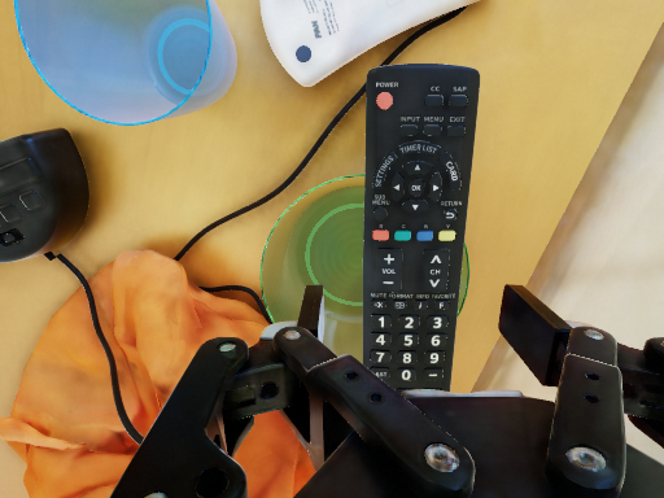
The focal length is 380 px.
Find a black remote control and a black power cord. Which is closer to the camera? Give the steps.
Black remote control: at (406, 130), depth ≈ 17.2 cm
Black power cord: at (269, 196), depth ≈ 23.8 cm
Depths: 17.2 < 23.8
Closer: black remote control
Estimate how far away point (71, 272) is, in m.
0.27
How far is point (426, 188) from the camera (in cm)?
18.1
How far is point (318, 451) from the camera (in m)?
0.10
